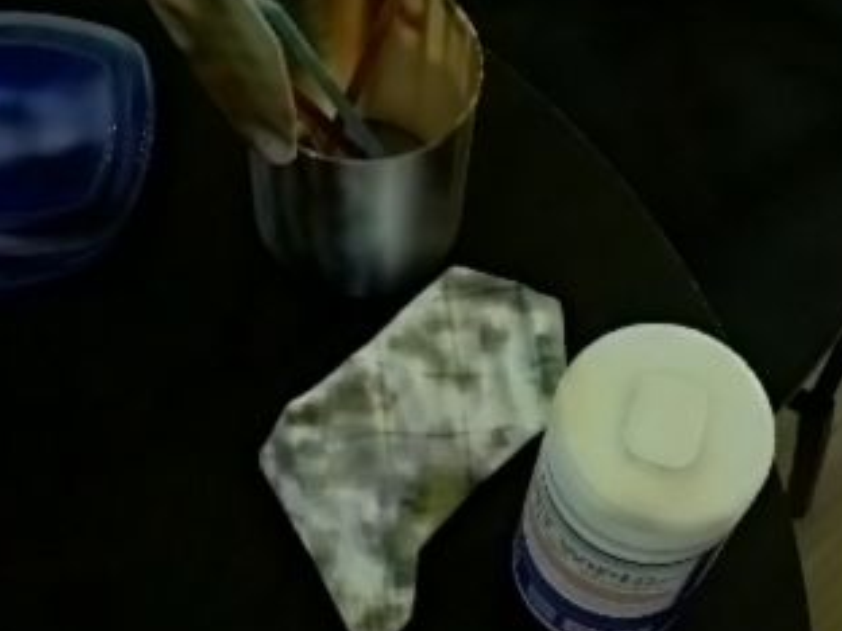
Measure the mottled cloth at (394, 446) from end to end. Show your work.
Physical size ≈ 20.6 cm
Edges: (315, 560), (511, 280)
Size in the image = √((511 − 315)² + (560 − 280)²) = 342 px
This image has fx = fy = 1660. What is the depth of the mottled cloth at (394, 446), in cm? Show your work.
Distance = focal length × physical size / size in the image = 1660 × 20.6 / 342 = 100.0 cm
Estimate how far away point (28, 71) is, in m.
1.052
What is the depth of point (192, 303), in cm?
101.7
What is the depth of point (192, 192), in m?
1.053
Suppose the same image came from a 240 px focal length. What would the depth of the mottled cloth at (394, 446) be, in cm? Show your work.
Distance = focal length × physical size / size in the image = 240 × 20.6 / 342 = 14.5 cm
